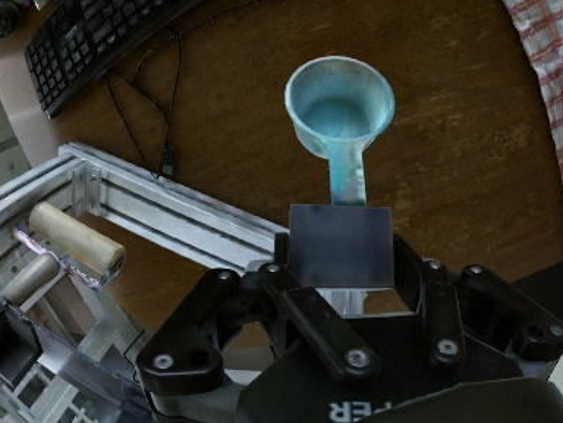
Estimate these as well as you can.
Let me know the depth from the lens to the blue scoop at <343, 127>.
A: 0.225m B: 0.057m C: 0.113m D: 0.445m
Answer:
A
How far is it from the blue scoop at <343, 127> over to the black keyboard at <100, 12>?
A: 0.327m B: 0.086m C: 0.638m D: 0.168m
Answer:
A
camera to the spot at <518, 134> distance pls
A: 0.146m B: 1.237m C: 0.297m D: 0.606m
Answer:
C
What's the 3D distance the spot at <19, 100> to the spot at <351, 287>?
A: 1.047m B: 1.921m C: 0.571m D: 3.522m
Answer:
C
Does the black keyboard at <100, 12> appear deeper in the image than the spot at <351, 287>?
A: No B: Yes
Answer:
B
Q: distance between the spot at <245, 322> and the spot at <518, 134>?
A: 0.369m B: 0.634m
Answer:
A
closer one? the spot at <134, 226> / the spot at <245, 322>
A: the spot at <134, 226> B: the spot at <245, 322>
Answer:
B
